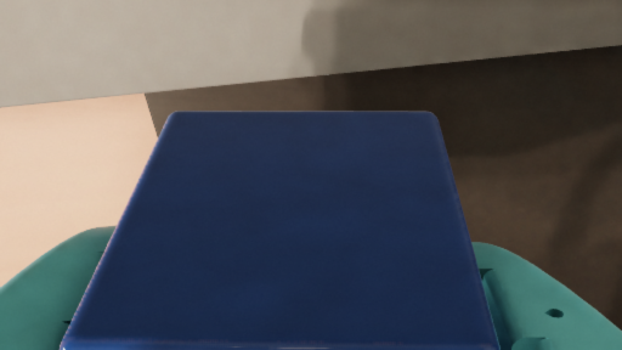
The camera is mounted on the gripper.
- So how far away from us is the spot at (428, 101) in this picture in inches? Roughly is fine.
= 4
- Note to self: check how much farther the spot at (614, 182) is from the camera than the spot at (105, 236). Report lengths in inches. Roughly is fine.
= 2
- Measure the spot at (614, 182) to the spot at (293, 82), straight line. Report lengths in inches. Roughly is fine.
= 2
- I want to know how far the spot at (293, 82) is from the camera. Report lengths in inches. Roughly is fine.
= 4
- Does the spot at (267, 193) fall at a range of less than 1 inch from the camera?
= no
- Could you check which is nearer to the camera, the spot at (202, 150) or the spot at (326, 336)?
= spot at (326, 336)
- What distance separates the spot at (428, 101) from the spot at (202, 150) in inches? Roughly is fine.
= 2
